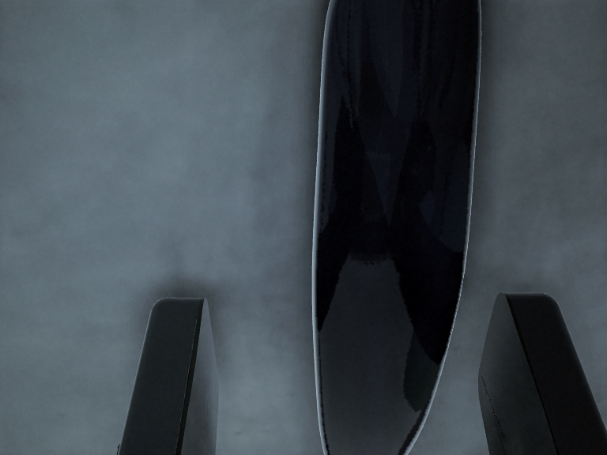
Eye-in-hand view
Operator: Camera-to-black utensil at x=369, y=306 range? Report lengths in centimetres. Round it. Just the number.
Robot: 8
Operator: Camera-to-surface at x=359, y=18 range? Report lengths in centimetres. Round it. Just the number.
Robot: 6
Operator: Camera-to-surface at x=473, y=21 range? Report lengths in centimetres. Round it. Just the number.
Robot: 6
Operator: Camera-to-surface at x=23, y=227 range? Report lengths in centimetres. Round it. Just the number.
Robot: 8
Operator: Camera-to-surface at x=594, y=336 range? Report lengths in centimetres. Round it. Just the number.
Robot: 12
